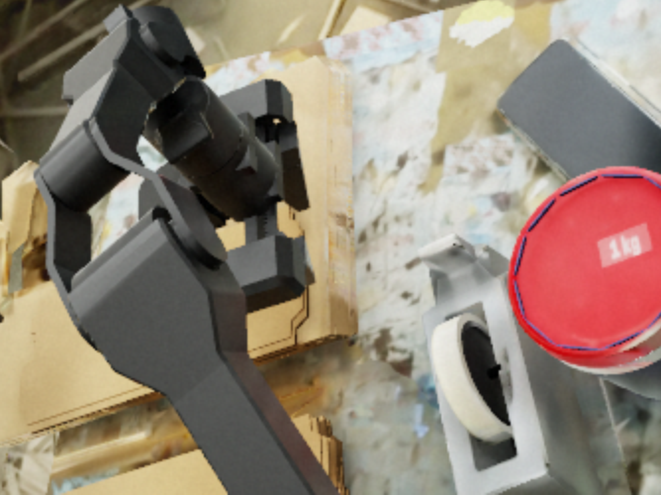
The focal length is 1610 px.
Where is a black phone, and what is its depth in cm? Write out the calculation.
Pixel: (555, 109)
Edge pixels: (557, 168), (625, 91)
Span in pixels = sqrt((625 - 557)^2 + (168 - 91)^2) = 103 px
True span: about 7.5 cm
Distance from the camera = focal length * true span / span in pixels = 1610 * 7.5 / 103 = 117.2 cm
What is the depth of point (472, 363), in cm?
106.2
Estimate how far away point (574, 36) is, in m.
1.261
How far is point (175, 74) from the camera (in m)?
1.060
